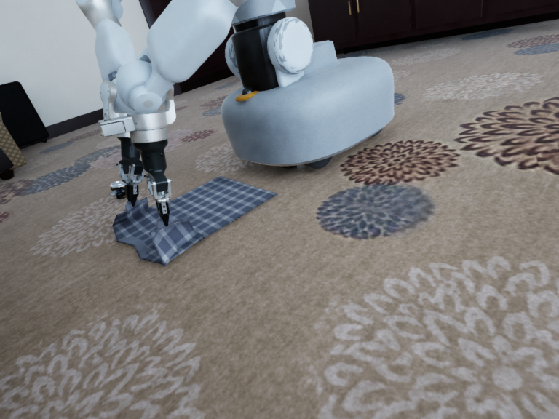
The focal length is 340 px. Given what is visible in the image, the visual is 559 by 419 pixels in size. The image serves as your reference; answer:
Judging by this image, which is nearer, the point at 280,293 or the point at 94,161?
the point at 280,293

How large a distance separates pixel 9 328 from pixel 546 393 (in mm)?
911

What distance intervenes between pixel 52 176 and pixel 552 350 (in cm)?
210.8

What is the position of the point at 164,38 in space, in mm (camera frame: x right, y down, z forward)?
(-203, -302, 594)

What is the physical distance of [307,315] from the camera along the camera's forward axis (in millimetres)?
541

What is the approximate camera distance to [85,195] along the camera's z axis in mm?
1371

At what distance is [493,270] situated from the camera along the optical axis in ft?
1.746

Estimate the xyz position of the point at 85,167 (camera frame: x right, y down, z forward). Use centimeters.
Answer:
(-103.4, -22.3, 179.6)

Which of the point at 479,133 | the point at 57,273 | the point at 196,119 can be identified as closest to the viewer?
the point at 57,273

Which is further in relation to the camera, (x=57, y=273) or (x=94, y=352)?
(x=57, y=273)

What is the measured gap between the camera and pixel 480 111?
1.162 metres

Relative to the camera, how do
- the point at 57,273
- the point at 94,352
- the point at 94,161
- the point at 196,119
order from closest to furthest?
the point at 94,352 → the point at 57,273 → the point at 94,161 → the point at 196,119

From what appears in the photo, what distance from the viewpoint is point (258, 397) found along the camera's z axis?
439 mm

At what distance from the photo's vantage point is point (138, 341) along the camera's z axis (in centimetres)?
57.8

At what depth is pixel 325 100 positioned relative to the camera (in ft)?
2.953

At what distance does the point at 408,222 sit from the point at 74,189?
4.633 feet

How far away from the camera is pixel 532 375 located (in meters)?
0.385

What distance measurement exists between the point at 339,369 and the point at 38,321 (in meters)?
0.630

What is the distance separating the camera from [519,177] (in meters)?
0.749

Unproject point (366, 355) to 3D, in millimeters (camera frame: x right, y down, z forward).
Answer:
(118, 197, 456)

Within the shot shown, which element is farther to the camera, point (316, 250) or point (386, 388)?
point (316, 250)

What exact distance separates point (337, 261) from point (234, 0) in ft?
1.615

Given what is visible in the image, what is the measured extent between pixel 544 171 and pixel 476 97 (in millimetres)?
688
